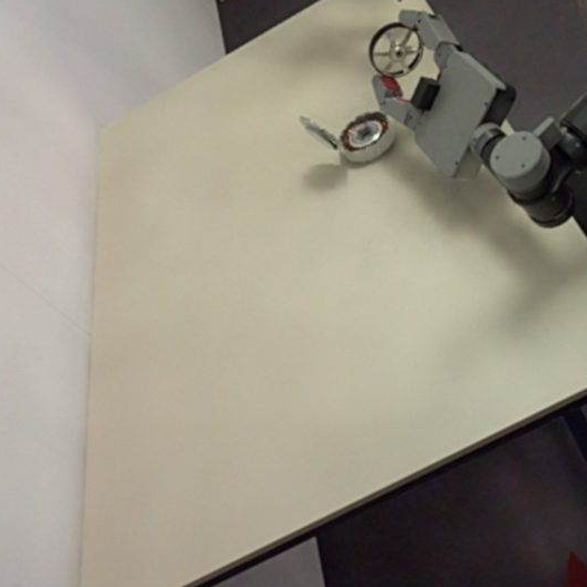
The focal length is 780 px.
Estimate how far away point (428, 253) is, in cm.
109.9
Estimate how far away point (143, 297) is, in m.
1.325
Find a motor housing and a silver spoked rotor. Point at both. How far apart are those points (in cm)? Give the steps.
Motor housing: at (353, 139), depth ≈ 130.4 cm
Silver spoked rotor: at (400, 49), depth ≈ 118.3 cm
Difference across the image ≈ 14.3 cm
Depth difference = 130.4 - 118.3 = 12.1 cm
Total distance = √(difference across the image² + depth difference²) = √(14.3² + 12.1²) = 18.7 cm
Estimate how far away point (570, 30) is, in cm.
258.2
